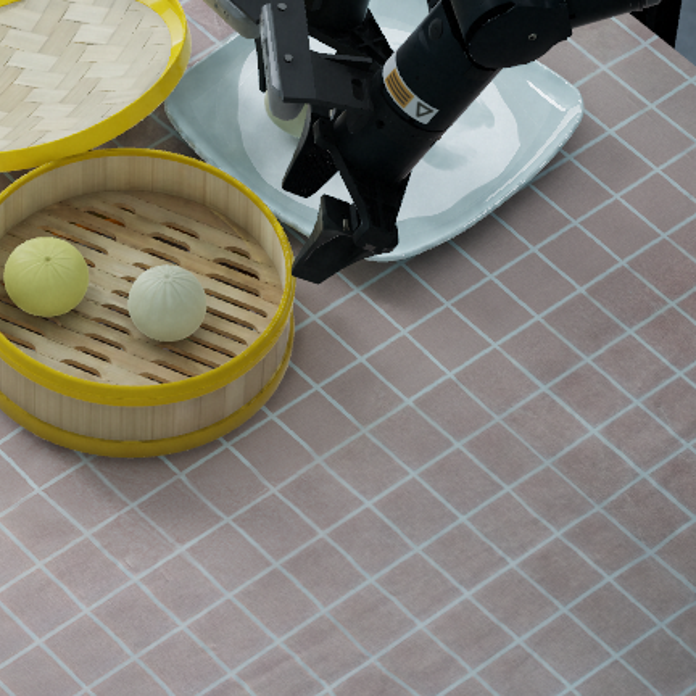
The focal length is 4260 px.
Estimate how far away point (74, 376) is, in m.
2.813
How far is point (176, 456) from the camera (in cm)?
280.2
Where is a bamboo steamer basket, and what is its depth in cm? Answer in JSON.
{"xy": [79, 197], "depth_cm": 291.7}
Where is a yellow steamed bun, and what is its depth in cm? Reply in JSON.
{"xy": [42, 261], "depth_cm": 282.8}
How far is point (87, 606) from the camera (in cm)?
272.2
